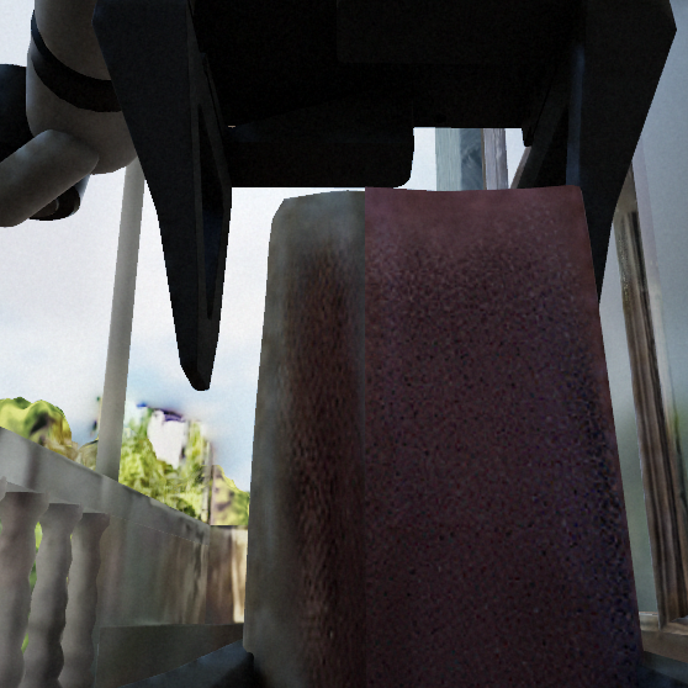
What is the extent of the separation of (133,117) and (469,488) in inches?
4.14

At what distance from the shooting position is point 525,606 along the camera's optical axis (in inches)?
3.22

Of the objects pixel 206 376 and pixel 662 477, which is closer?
pixel 206 376

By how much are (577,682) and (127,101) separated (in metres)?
0.131

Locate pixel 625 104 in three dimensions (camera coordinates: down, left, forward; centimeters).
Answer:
(-4.9, -5.8, 14.7)

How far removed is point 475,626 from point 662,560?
0.488 m

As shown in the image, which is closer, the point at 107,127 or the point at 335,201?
the point at 335,201

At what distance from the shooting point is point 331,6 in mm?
180

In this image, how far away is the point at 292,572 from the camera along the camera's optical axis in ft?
0.284

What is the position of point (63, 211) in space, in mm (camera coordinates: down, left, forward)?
(-89, 189, 491)

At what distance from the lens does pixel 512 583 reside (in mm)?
82

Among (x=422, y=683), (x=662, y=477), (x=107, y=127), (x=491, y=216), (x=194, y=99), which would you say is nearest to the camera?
(x=422, y=683)

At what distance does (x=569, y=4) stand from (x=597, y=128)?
0.096 feet

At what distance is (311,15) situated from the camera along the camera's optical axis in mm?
183

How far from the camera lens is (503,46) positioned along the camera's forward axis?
164mm

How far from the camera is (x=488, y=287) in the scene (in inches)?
3.78

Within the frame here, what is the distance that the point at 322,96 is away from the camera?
20.9 cm

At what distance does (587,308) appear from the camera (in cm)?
9.4

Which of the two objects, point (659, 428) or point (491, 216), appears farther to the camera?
point (659, 428)

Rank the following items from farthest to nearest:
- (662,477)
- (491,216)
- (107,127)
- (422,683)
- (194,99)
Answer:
(662,477), (107,127), (194,99), (491,216), (422,683)

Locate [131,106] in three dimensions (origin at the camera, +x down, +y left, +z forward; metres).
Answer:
(-0.048, 0.043, 0.148)

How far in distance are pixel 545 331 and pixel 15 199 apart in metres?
0.418

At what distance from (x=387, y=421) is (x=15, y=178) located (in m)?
0.405
